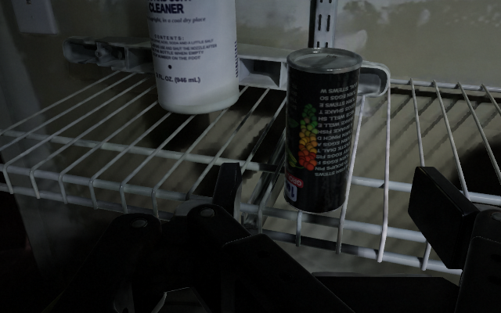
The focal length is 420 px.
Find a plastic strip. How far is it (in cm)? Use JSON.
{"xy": [127, 55], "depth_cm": 51.6}
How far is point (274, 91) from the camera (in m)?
0.575
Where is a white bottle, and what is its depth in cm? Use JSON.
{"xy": [182, 41], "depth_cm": 35.5}
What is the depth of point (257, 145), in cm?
33.6
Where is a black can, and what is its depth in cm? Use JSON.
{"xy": [313, 70], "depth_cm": 20.9}
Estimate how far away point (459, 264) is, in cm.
13.1
